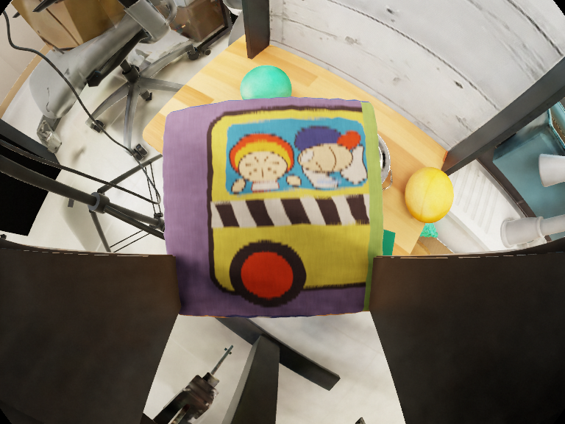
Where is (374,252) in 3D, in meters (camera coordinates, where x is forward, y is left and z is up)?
(0.075, -0.031, -0.013)

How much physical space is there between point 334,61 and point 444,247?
1.203 feet

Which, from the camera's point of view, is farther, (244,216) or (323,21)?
(323,21)

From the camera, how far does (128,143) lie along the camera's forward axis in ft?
2.596

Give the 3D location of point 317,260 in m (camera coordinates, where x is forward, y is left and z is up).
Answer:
(0.074, -0.011, -0.016)

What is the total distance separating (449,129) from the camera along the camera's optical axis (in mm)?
253

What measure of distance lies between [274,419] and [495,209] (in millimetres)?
531

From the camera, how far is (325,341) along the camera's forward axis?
0.760 meters

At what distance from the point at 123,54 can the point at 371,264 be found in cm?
86.7

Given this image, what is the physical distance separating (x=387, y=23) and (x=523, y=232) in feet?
1.100

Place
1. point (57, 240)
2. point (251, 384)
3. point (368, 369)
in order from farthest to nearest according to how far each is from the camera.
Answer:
point (57, 240) > point (368, 369) > point (251, 384)

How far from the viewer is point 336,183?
0.074m

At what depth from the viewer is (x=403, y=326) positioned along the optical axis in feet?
0.170

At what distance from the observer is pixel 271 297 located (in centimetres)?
7.5

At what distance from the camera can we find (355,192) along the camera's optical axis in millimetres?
74

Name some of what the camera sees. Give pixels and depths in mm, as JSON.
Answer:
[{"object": "chair", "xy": [83, 65], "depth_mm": 418}, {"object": "grey faucet spout", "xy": [544, 161], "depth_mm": 136}, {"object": "colorful printed cube", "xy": [239, 224], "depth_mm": 74}, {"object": "yellow ball", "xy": [427, 182], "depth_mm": 224}]

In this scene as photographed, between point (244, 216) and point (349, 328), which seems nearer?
point (244, 216)

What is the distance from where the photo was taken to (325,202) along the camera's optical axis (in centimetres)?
7.4
